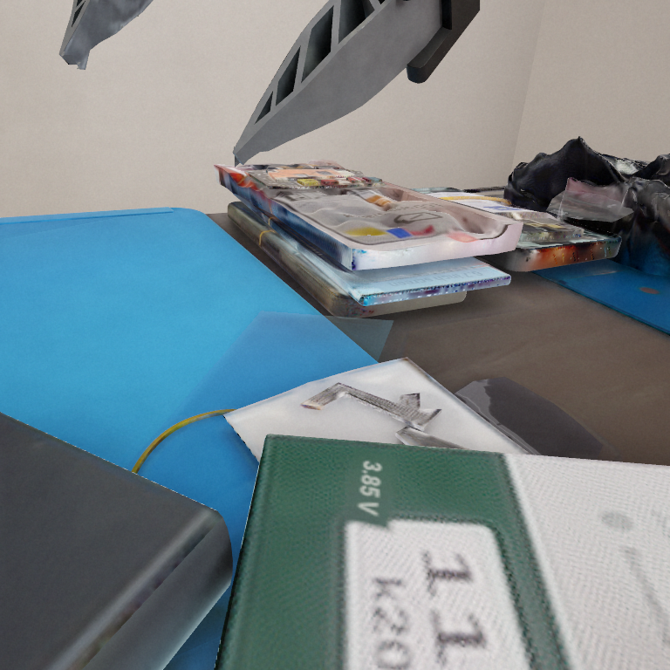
Q: Find the depth of the spot at pixel 349,448. (in centimeters) Round it. Write numbers in words.
A: eleven centimetres
Q: Find the depth of the small grey metallic strip near 410,403. (in centimeters) Round it. Write numbers in words.
A: fifteen centimetres
Q: Find the depth of the flat multicoloured package near 409,226. (in centimeters) Round it. Write numbers in words.
A: twenty-four centimetres
Q: Find the depth of the spot at pixel 188,310. (in centimeters) Round it. Write numbers in words.
A: twenty-one centimetres
Q: Find the depth of the spot at pixel 536,255. (in centimeters) Round it. Write numbers in words.
A: twenty-seven centimetres
